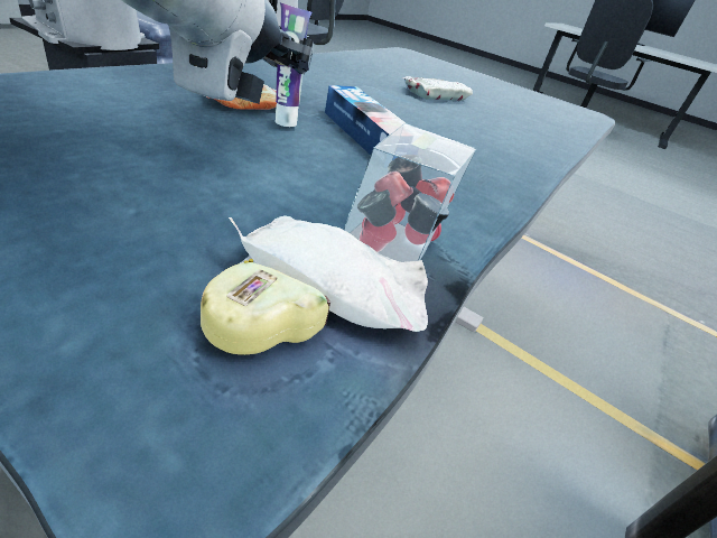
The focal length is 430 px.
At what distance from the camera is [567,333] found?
63.01 inches

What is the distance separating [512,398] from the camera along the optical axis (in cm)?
129.9

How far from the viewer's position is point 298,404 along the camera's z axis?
27.9 centimetres

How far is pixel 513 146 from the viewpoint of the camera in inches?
31.88

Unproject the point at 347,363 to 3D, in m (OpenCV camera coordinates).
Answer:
(-0.008, 0.069, 0.314)

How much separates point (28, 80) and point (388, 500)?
3.403 ft

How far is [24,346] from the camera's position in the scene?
274 mm

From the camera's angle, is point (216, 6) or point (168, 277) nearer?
point (168, 277)

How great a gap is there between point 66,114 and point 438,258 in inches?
19.89

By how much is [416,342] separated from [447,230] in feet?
0.647

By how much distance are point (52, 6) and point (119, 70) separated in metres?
0.195

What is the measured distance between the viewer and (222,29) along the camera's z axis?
0.398 meters

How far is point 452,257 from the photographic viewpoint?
45.7 cm

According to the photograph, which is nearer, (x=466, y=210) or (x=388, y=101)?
(x=466, y=210)

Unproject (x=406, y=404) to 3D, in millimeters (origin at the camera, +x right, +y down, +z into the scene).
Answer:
(134, 380, 1207)

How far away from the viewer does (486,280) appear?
1.775 m

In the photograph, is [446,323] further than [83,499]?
Yes
